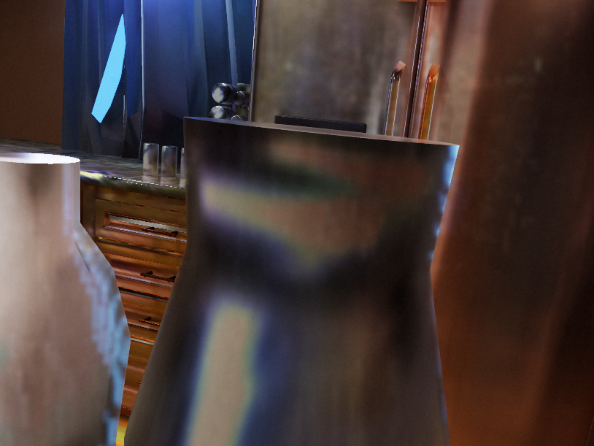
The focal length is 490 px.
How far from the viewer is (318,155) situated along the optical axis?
9.9 centimetres

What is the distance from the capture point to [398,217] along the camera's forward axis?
0.108 m

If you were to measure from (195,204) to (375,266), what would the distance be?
0.045 meters

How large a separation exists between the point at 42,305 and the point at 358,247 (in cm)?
9.5

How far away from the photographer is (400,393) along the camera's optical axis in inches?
4.48

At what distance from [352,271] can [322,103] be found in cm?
107.2

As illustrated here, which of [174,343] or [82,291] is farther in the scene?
[82,291]

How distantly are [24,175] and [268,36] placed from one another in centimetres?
109.4

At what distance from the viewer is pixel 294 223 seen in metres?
0.104

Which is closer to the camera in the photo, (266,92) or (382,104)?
(382,104)

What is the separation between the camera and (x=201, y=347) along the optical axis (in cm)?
11.4

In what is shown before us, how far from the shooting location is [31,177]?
143mm

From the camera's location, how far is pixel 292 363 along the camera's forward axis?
0.107 metres

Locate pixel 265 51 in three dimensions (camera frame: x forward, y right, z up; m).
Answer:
(1.161, -0.072, 0.403)

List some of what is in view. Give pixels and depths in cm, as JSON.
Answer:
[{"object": "dark jug", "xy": [295, 322], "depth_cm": 10.7}]

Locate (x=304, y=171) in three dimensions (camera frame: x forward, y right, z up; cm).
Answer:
(10.0, 0.2, 1.0)

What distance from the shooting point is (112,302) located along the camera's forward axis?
6.37 inches

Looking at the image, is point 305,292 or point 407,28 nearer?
point 305,292
